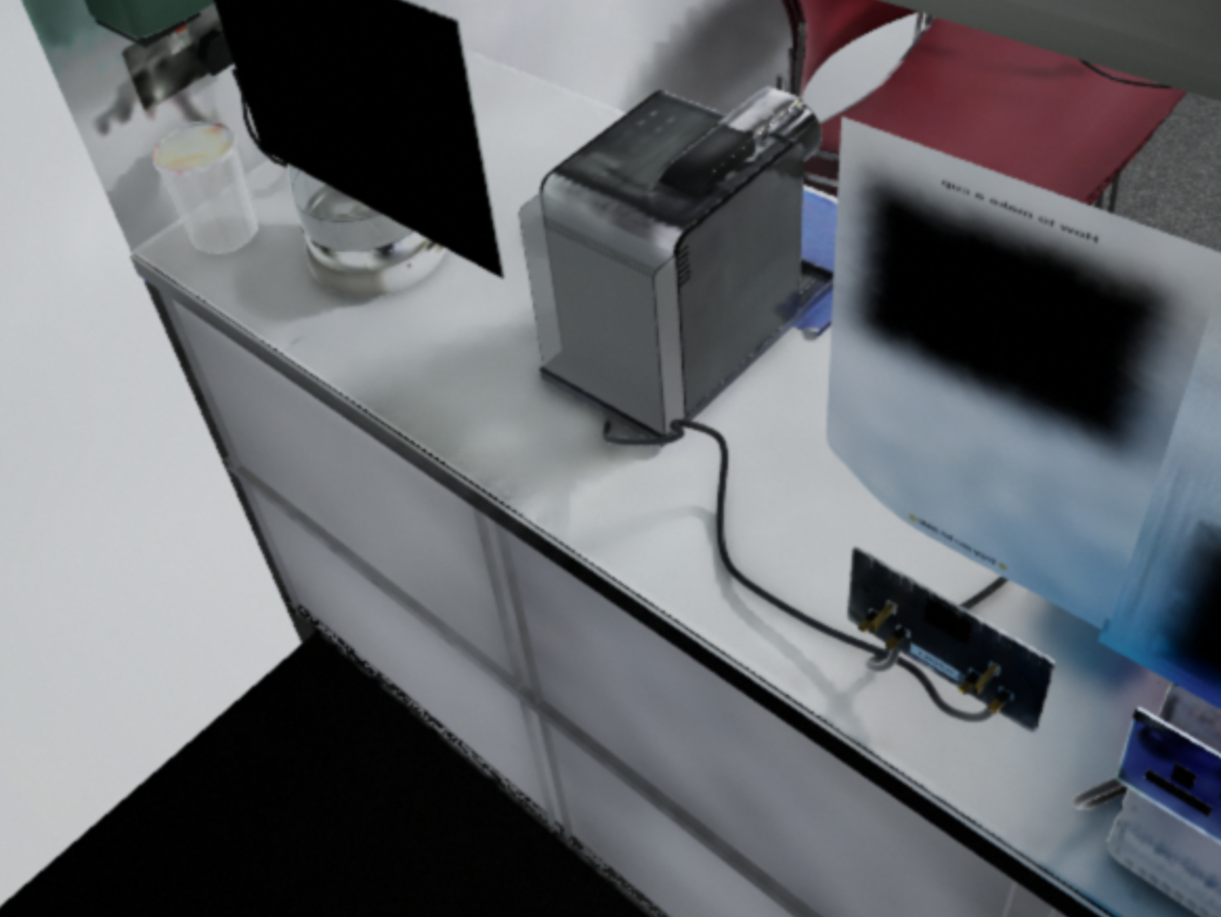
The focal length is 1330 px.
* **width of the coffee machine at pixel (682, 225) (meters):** 0.38
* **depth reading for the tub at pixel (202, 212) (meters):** 1.62
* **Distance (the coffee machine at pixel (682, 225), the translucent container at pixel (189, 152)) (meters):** 0.68
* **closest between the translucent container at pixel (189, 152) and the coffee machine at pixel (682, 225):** coffee machine
